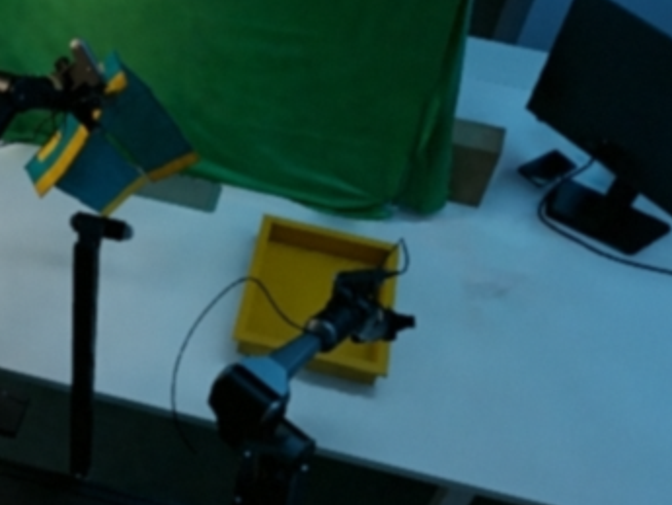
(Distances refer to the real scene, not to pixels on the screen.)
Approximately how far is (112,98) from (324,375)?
26.70 inches

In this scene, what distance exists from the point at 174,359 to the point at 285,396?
54.4 centimetres

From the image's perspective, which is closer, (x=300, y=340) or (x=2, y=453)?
(x=300, y=340)

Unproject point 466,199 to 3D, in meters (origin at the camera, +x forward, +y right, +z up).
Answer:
(2.261, 0.300, 0.125)

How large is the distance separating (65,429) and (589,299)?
136.4cm

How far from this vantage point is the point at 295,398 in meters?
1.785

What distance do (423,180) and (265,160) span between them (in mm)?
353

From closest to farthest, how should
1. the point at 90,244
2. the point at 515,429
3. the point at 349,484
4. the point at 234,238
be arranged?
the point at 90,244 → the point at 515,429 → the point at 234,238 → the point at 349,484

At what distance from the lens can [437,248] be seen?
84.73 inches

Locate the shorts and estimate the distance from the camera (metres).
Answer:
[108,188], 1.850 metres

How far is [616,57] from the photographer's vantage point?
2.204 meters

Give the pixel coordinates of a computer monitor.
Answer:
(639, 106)

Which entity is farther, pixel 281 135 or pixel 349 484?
pixel 349 484

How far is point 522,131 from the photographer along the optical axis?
252.6 centimetres

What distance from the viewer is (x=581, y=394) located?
194.7 cm

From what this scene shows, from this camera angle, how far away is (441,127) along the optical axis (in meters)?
2.001

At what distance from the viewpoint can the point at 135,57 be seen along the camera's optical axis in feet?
6.399

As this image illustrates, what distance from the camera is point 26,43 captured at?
1.951 m

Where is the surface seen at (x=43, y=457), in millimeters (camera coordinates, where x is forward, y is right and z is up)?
(2385, -767, -540)
